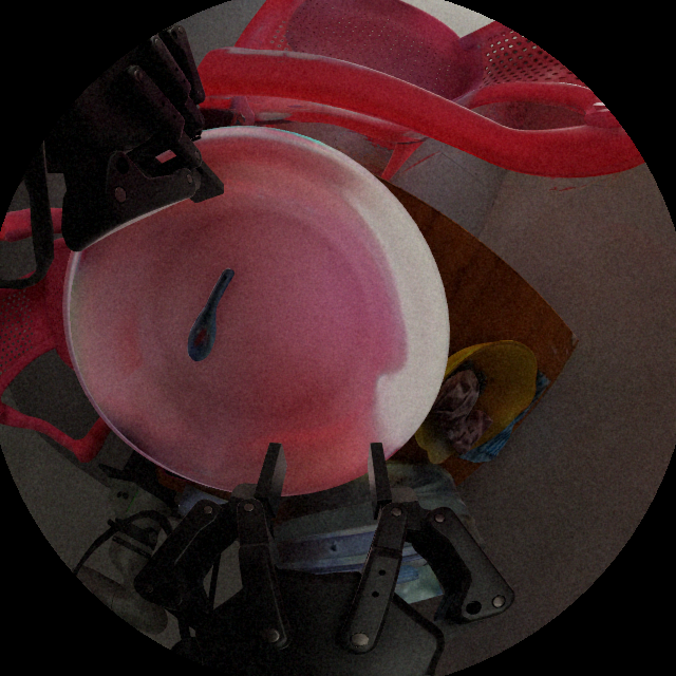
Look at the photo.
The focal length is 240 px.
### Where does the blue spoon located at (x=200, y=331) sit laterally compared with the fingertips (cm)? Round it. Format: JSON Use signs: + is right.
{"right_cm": -14}

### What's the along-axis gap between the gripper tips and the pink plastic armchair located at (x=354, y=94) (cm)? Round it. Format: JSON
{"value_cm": 7}

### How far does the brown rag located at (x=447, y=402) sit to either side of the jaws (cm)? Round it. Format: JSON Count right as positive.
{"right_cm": 13}

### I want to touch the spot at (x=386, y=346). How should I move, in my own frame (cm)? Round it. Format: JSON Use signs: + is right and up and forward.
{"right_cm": 5, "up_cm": 2, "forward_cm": 11}

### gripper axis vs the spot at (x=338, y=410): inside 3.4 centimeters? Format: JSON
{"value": false}

